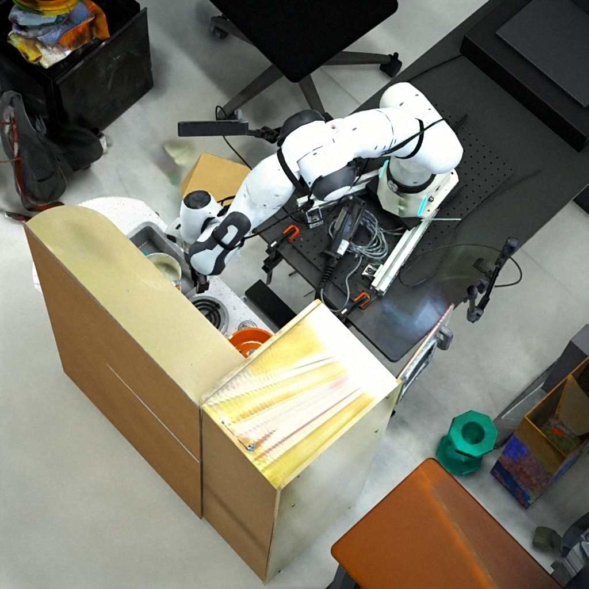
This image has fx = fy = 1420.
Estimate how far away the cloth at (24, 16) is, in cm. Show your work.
Actual size ≈ 11.1 cm
Edge pixels: (9, 12), (47, 22)
Apparent size = √((47 - 9)² + (22 - 12)²) = 39 px
Depth = focal length · actual size / apparent size = 1420 · 11.1 / 39 = 404.2 cm
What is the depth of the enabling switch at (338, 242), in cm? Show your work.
Actual size ≈ 25.6 cm
Edge pixels: (318, 285), (359, 197)
Apparent size = √((359 - 318)² + (285 - 197)²) = 97 px
Depth = focal length · actual size / apparent size = 1420 · 25.6 / 97 = 374.8 cm
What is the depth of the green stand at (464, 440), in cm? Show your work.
Actual size ≈ 12.5 cm
Edge pixels: (448, 431), (486, 453)
Apparent size = √((486 - 448)² + (453 - 431)²) = 44 px
Depth = focal length · actual size / apparent size = 1420 · 12.5 / 44 = 403.4 cm
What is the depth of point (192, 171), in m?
4.426
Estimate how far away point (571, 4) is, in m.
3.971
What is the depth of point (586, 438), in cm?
376.8
